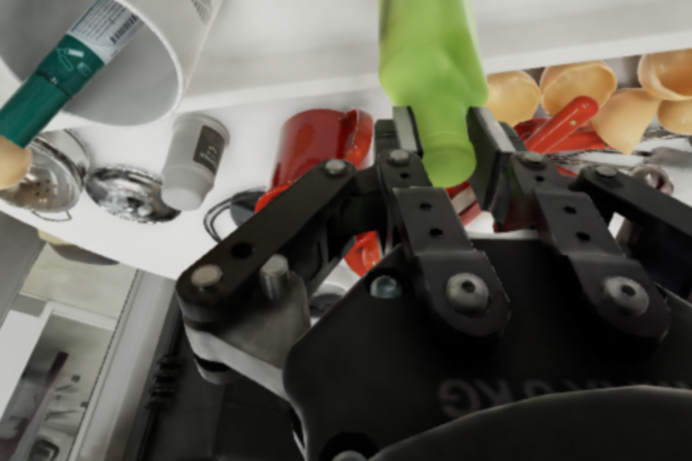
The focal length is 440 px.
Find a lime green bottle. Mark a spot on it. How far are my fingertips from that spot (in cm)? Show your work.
Where the fingertips would meet: at (435, 131), depth ~ 16.6 cm
Lime green bottle: at (428, 82), depth ~ 15.2 cm
Ahead = object depth - fingertip depth = 15.2 - 16.6 = -1.4 cm
Right of the fingertips ~ -0.5 cm
Down from the fingertips ~ -1.5 cm
Total distance = sqrt(ahead**2 + right**2 + down**2) = sqrt((-1.4)**2 + (-0.5)**2 + (-1.5)**2) = 2.1 cm
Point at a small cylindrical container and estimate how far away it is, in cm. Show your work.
Location: (204, 141)
Opposite edges: (182, 209), (206, 114)
Size in the image = sqrt((206 - 182)**2 + (209 - 114)**2) = 98 px
Physical size ~ 7.8 cm
Distance = focal length * physical size / size in the image = 440 * 7.8 / 98 = 35.0 cm
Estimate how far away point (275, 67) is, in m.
0.292
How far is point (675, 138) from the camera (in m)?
0.355
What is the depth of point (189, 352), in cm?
90.6
